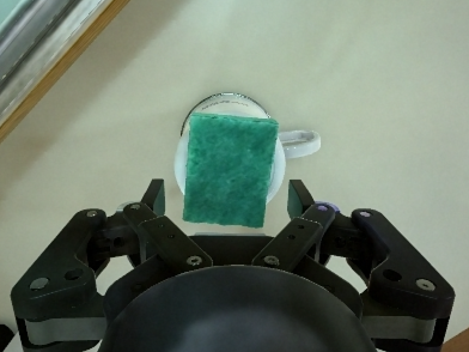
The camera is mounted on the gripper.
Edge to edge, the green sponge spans 0.059 m.
